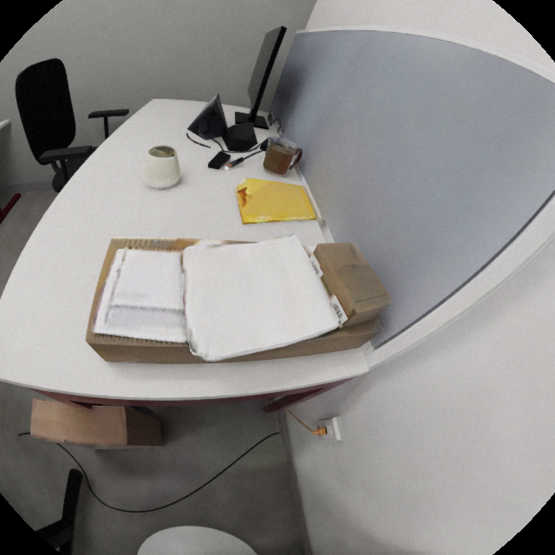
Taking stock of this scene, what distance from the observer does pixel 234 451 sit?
83.8 cm

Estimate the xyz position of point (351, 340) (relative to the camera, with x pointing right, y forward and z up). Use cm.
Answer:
(12.4, 38.4, -10.5)

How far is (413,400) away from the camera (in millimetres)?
364

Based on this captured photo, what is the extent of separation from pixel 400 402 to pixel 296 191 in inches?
25.12

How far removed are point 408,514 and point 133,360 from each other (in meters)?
0.61

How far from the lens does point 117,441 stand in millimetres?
403

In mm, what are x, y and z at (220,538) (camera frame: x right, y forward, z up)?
(-232, 551, -1063)

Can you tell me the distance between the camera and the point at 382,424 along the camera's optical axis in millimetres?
424

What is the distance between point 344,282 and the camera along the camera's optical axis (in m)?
0.34

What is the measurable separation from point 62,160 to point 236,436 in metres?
1.43

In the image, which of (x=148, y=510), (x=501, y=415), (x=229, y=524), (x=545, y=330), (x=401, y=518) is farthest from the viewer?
(x=229, y=524)

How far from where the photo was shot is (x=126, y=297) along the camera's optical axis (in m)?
0.28

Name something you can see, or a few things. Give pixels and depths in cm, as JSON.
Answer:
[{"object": "brown mug", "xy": [276, 150], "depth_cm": 68.1}, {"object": "long carton", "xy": [344, 336], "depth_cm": 35.5}, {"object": "small carton", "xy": [350, 305], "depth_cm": 32.1}, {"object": "white paper packet", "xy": [145, 293], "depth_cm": 29.1}, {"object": "folded white bag", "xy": [231, 279], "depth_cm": 32.7}, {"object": "yellow envelope", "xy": [260, 205], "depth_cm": 61.5}]

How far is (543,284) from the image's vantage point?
170 mm

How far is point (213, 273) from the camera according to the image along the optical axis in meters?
0.32

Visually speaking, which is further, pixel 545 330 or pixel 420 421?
pixel 420 421

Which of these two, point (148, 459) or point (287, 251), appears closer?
point (287, 251)

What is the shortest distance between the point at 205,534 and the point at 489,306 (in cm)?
120.0
